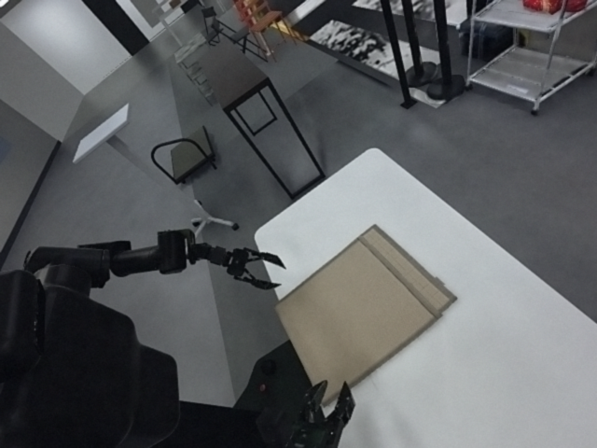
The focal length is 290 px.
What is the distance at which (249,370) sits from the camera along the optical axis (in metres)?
1.752

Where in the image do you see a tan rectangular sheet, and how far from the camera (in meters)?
(337, 300), 0.868 meters

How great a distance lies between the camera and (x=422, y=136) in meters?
2.139

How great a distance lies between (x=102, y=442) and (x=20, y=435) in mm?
120

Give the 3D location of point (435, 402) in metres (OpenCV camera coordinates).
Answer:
(0.296, 0.386, 0.637)

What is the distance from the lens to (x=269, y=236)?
3.782 feet

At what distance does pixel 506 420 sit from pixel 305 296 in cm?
54.2

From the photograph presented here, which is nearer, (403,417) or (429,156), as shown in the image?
(403,417)

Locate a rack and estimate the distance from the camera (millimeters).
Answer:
(547, 69), 1603 millimeters

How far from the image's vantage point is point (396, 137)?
2.252m

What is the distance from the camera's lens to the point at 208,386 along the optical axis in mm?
1817

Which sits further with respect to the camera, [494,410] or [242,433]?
[242,433]

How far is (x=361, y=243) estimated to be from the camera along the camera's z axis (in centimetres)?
93.3

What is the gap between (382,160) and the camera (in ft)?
3.569

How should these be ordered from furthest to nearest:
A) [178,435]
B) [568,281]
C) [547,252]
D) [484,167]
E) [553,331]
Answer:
[484,167], [547,252], [568,281], [178,435], [553,331]

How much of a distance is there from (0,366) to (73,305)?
0.179 m

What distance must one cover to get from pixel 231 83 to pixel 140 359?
180.1 centimetres

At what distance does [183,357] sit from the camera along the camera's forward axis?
2.031m

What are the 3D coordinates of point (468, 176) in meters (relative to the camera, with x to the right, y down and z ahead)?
(1.034, -0.286, 1.788)
